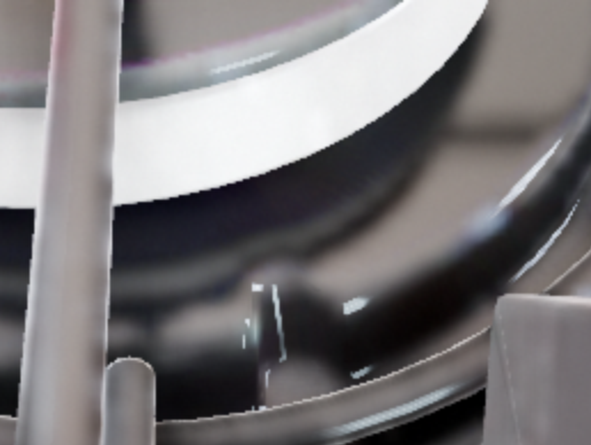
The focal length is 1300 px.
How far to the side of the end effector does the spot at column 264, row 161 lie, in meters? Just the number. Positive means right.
0.006

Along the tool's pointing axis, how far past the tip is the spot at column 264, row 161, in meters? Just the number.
0.042

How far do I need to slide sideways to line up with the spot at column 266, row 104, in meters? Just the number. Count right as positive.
0.006

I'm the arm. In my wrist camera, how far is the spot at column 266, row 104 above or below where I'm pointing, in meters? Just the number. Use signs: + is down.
-0.008

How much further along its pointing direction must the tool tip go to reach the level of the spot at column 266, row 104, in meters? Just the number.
0.042

